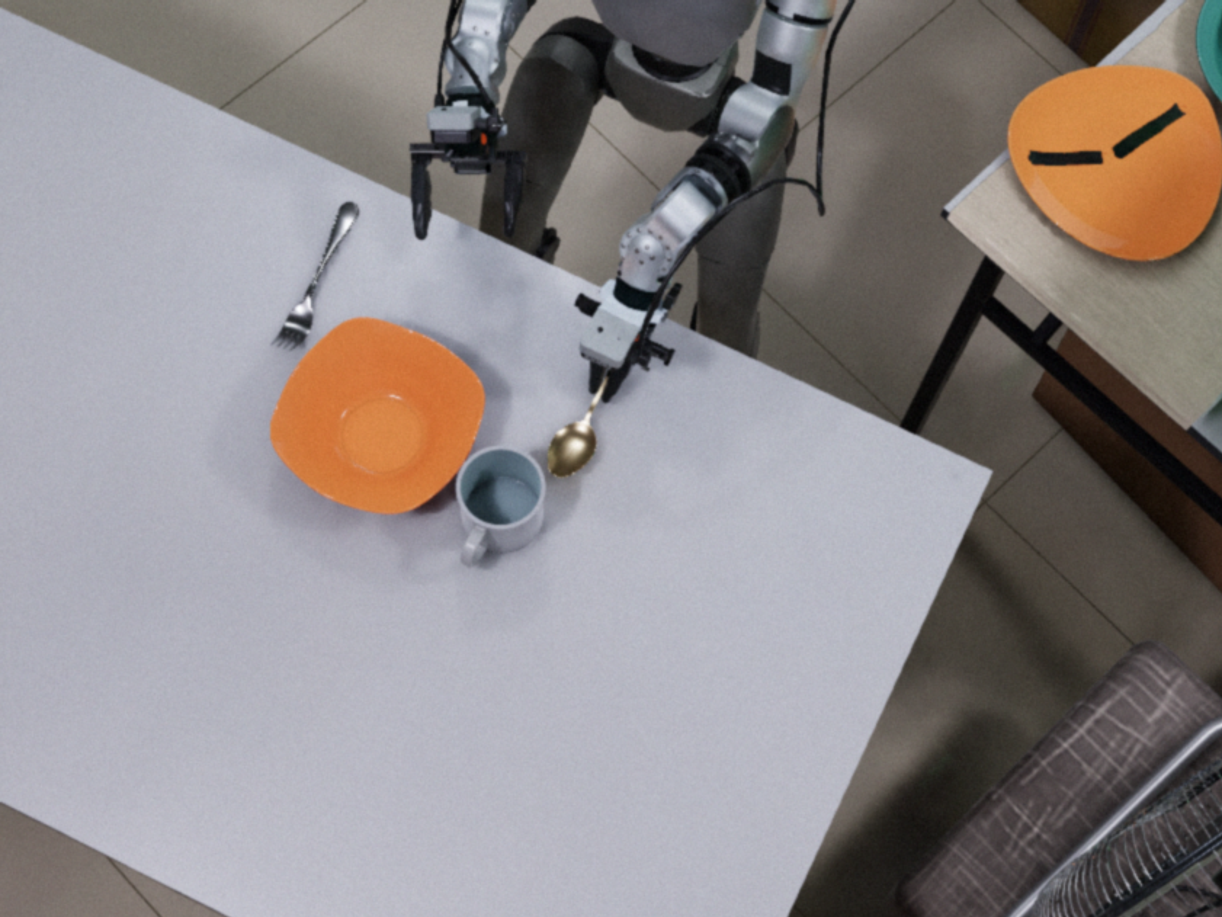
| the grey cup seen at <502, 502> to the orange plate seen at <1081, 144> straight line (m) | 0.8 |
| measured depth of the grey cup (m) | 2.2 |
